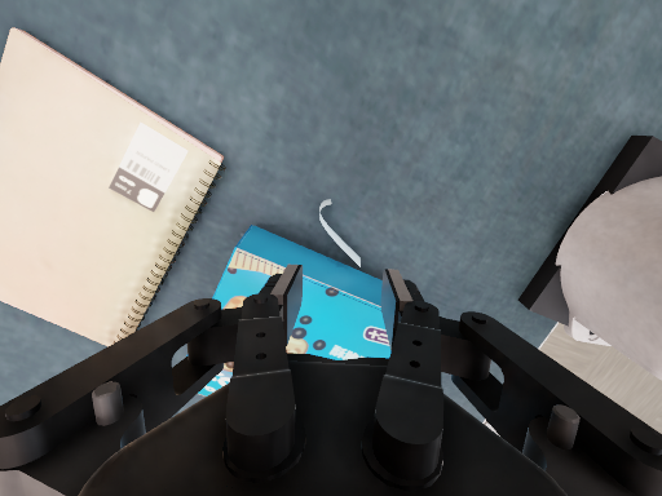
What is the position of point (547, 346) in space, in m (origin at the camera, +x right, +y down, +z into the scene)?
(0.877, 0.397, 1.259)

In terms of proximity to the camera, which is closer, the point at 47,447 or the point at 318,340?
the point at 47,447

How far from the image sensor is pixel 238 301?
0.240 meters

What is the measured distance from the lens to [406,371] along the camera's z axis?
72mm

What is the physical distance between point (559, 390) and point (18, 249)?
368mm

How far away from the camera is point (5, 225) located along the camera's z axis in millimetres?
263

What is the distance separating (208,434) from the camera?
0.063 metres

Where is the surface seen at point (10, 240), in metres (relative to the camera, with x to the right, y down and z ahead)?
(-0.259, -0.007, 0.268)

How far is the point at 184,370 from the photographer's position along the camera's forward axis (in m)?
0.108

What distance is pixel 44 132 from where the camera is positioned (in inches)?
9.33

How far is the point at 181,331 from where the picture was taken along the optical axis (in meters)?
0.094

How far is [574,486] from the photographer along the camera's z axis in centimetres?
6.1

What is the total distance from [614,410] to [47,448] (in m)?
0.118

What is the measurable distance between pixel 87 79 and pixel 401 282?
0.846 feet

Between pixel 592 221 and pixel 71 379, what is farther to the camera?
pixel 592 221

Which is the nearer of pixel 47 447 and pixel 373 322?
pixel 47 447

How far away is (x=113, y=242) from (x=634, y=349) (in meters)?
0.420

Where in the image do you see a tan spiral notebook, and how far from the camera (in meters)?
(104, 221), 0.263 meters
